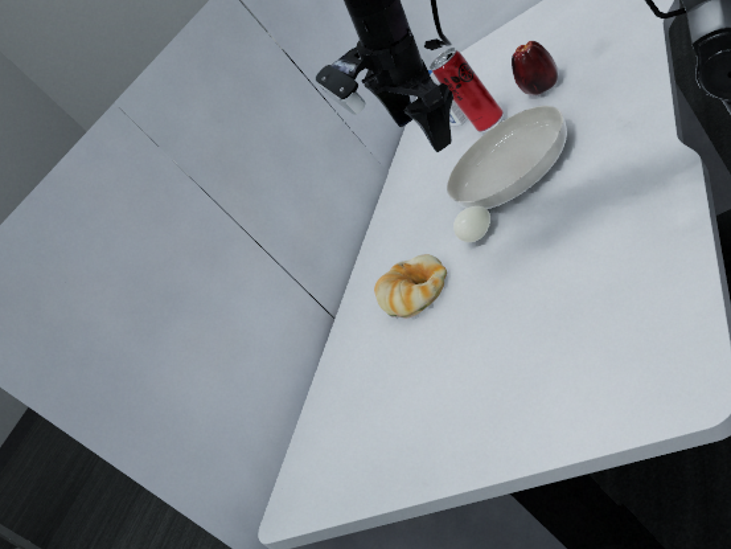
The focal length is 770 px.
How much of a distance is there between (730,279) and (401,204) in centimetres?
89.1

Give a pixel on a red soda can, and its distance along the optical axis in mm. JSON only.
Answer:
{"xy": [443, 70], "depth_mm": 1270}

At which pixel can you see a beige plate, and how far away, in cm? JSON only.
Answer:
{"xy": [485, 176], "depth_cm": 120.7}

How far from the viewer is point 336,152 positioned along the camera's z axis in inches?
55.13

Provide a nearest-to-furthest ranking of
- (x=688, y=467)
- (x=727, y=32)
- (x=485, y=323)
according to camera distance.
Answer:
(x=727, y=32) < (x=485, y=323) < (x=688, y=467)

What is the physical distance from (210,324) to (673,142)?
0.637 metres

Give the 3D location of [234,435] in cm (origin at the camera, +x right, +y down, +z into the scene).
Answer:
(-16.6, 20.5, 99.6)

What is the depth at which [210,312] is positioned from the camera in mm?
1041

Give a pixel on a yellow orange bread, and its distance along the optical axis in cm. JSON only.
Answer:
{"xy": [403, 296], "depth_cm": 105.6}

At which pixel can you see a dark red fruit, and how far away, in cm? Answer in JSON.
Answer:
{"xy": [542, 68], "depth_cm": 125.2}

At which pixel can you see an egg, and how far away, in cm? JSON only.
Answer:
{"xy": [471, 229], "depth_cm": 106.2}

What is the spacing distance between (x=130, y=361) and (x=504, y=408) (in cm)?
43.7

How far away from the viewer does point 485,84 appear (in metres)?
1.495

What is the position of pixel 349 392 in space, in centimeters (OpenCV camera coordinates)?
(-2.1, 15.8, 104.3)

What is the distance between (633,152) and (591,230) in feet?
0.455

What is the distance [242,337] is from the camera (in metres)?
1.067

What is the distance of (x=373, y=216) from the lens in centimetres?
141.1

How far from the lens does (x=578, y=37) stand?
135.2cm

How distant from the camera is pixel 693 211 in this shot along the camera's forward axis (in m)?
0.821

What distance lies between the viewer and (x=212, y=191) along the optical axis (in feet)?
3.696

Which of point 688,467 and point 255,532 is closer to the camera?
point 255,532

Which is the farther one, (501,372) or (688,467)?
(688,467)
